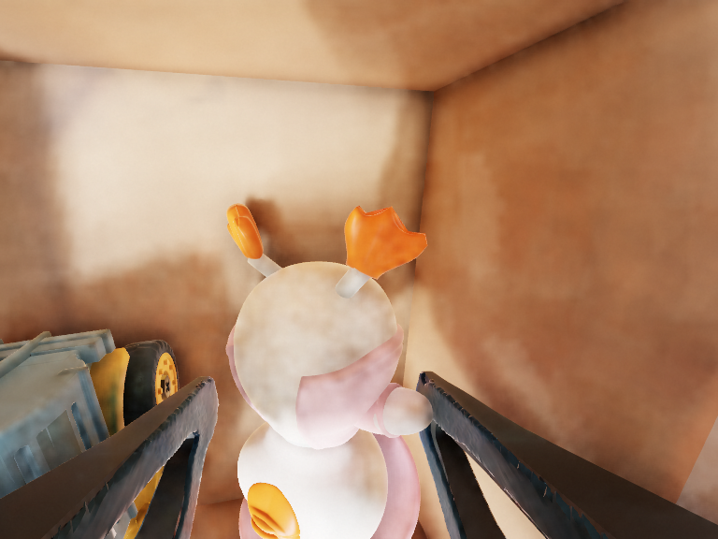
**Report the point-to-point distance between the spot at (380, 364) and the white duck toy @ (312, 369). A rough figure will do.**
approx. 2 centimetres

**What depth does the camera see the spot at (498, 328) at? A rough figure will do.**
approx. 9 centimetres

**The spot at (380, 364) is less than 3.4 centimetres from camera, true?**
no

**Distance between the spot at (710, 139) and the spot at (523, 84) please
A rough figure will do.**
approx. 4 centimetres

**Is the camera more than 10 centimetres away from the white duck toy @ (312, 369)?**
no

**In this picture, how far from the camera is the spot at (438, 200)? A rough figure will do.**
approx. 12 centimetres

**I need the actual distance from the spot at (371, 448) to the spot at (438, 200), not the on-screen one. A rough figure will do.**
approx. 9 centimetres

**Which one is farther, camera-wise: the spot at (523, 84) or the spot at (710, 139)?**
the spot at (523, 84)

